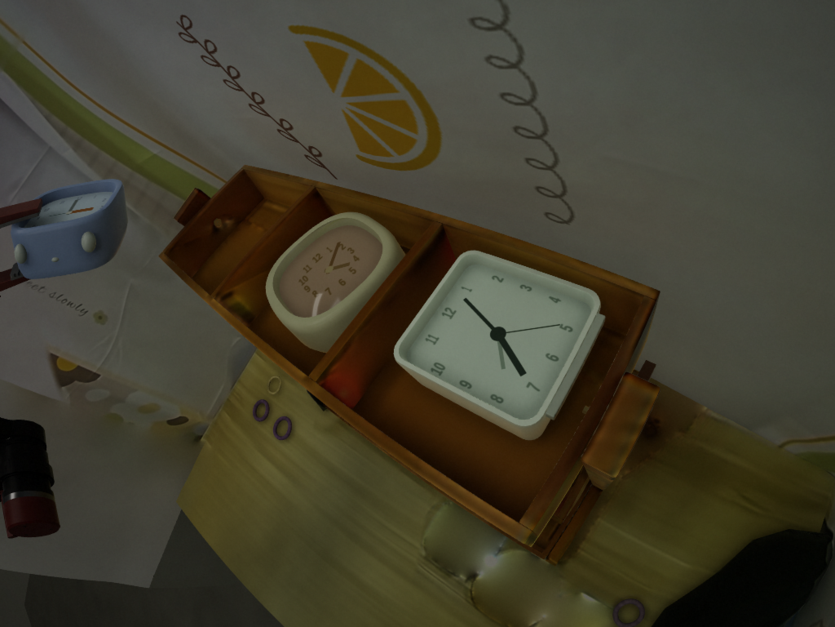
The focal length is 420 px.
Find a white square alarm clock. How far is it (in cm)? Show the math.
Location: (494, 305)
Edge pixels: (462, 406), (535, 269)
Apparent span = √((535 - 462)² + (406 - 269)²) = 155 px
Real span ≈ 8.2 cm
Distance = focal length · real span / apparent span = 420 · 8.2 / 155 = 22.2 cm
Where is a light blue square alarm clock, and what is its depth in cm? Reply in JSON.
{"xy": [41, 242], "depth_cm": 20.3}
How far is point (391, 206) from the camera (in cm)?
27.0
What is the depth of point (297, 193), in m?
0.35
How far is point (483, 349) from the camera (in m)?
0.21
